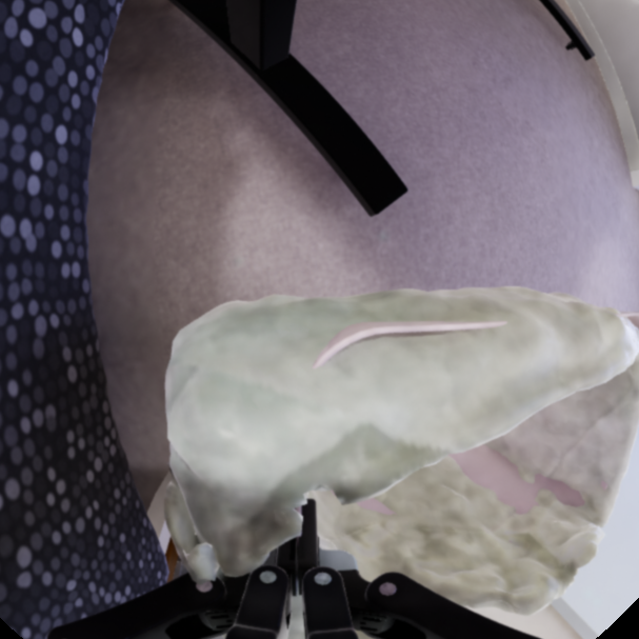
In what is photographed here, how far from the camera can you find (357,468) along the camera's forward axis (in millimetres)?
71

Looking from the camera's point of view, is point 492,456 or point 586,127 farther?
point 586,127

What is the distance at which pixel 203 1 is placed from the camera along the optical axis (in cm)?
28.2

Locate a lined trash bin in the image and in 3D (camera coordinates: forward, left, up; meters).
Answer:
[436,411], at (0.079, -0.033, -0.026)

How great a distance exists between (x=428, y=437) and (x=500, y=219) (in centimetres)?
60.4

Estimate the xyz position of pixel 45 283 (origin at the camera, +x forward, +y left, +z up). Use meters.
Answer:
(0.118, 0.148, 0.016)

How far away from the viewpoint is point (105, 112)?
0.362 metres

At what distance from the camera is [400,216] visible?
485 millimetres

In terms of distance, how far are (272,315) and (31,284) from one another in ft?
0.435

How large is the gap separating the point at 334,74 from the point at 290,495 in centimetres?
60.0

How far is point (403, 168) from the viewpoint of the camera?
0.473m

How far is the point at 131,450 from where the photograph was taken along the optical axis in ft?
1.530

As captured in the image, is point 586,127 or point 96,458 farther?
point 586,127

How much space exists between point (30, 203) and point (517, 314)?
0.745 feet

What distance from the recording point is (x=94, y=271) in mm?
410

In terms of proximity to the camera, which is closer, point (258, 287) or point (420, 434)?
point (420, 434)

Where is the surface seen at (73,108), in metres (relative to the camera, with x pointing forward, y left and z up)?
(0.117, 0.160, 0.134)

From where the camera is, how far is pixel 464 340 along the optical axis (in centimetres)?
8.5
